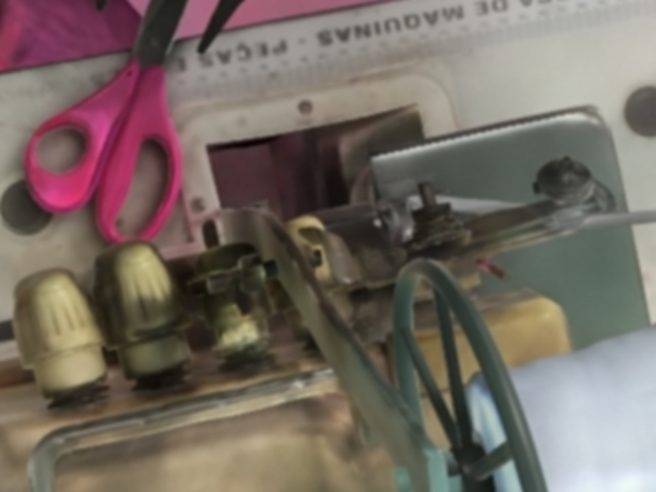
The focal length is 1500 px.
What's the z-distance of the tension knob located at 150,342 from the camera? 513 millimeters.
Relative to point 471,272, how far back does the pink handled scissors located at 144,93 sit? 199 millimeters.
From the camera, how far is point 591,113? 628 millimeters.
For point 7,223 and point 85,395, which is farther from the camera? Point 7,223.
